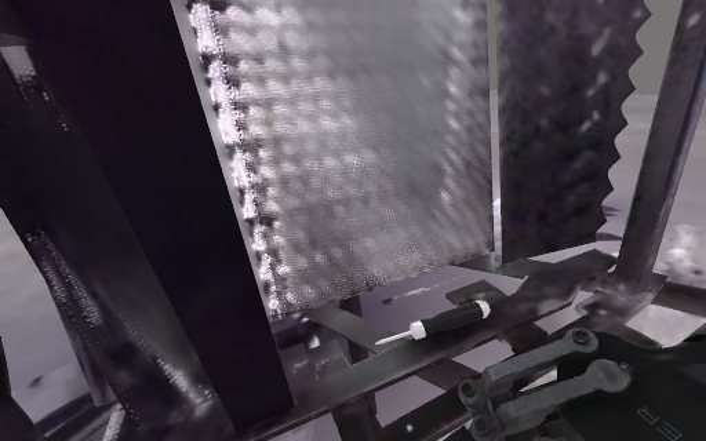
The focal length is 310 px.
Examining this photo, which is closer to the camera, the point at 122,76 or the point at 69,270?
the point at 122,76

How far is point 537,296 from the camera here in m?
0.29

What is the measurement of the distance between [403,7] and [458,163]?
0.10m

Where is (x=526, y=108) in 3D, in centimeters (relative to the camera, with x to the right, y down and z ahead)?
(13.1, -8.5, 23.4)

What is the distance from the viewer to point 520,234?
0.28 meters

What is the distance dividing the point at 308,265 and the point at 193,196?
8.2 centimetres

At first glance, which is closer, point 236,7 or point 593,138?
point 236,7

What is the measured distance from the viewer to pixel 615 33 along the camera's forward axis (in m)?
0.20

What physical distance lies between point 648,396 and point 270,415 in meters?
0.21

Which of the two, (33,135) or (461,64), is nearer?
(33,135)

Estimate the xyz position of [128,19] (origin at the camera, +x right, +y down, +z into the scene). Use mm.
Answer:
(-83, -75, 116)

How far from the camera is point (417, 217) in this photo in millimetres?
225

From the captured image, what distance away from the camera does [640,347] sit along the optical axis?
11.1 centimetres

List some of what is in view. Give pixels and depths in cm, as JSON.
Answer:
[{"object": "black handled screwdriver", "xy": [426, 324], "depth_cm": 25.5}]

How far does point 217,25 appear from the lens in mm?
144

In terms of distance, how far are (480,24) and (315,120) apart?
0.13 m

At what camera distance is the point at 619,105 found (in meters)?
0.22

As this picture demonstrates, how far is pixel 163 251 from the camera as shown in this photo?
5.95 inches
